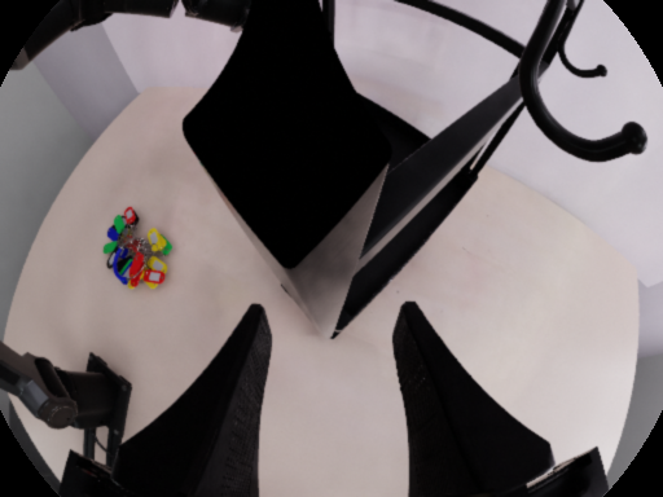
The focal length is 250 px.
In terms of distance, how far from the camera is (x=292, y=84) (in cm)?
1.7

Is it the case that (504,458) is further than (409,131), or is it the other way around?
(409,131)

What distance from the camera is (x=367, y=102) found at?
270 mm

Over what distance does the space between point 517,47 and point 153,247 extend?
0.523m

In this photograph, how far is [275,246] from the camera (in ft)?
0.121

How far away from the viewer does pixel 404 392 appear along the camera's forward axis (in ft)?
0.256

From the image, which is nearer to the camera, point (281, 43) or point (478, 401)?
point (281, 43)

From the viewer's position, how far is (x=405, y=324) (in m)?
0.080

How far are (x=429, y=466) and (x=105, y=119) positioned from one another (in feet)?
5.886

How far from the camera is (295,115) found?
0.81 inches

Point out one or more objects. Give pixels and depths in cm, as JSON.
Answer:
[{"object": "black rack", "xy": [299, 190], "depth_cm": 3.1}]

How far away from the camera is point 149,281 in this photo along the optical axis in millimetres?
344

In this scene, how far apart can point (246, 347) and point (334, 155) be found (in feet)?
0.209

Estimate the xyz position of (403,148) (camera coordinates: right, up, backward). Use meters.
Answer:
(0.079, 0.111, -0.258)

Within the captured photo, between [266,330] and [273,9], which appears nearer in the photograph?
[273,9]

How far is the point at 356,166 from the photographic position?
0.069ft

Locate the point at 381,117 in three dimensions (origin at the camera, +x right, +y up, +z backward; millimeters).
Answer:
(59, 156, -271)
